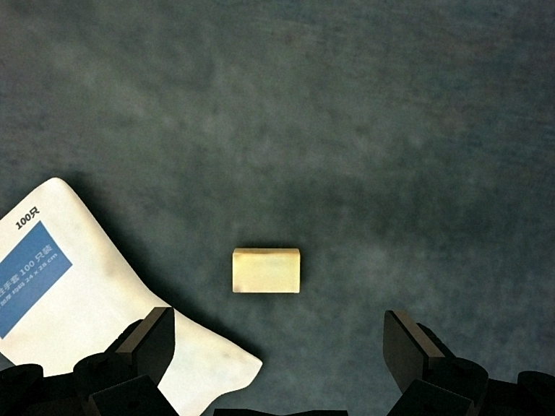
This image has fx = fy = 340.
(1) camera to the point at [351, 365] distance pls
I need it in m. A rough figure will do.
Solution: Roughly 0.23 meters.
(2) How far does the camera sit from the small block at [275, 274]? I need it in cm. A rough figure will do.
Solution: The depth is 21 centimeters.
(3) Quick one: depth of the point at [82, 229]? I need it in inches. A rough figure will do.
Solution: Somewhere near 8 inches.
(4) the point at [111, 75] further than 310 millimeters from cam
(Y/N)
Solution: N
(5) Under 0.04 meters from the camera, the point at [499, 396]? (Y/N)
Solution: N
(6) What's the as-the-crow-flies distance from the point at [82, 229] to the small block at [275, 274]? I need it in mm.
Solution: I'd say 115 millimeters.
